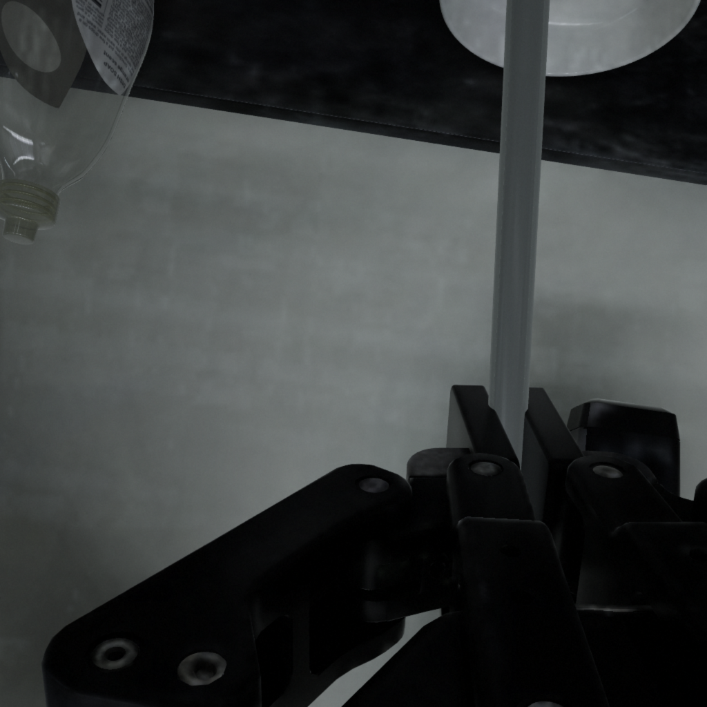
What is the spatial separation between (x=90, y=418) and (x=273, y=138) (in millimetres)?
202

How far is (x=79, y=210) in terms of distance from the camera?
18.57 inches

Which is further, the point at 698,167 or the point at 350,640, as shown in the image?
the point at 698,167

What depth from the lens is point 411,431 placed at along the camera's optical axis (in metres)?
0.455

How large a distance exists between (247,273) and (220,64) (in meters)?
0.132

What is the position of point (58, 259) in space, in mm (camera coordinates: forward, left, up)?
(464, 173, 55)

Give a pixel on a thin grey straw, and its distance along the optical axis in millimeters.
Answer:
[523,242], 148 millimeters

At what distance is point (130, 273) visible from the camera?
0.465 metres

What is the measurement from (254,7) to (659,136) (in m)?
0.267

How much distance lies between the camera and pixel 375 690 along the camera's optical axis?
0.274ft

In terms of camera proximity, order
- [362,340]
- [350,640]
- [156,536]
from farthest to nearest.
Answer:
1. [362,340]
2. [156,536]
3. [350,640]

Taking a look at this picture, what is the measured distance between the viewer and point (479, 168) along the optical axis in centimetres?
49.6

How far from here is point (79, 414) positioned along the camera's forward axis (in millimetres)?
444

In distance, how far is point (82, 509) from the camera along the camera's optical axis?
1.418ft

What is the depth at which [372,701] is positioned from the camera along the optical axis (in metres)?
0.082

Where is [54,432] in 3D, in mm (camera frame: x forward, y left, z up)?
(441, 167, -44)

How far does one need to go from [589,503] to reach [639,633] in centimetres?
2.6
